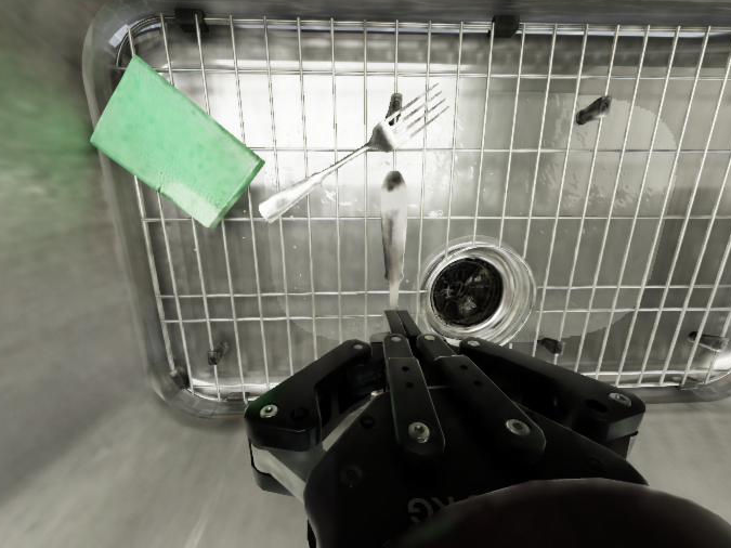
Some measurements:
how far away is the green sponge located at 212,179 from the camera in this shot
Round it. Looks like 9 in.
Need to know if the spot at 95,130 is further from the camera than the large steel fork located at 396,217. yes
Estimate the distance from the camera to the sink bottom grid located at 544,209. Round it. Maybe 11 in.
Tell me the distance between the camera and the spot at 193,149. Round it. About 9 in.
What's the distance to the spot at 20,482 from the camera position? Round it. Approximately 6 in.
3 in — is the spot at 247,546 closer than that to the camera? no
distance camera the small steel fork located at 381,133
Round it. It's 9 in away.
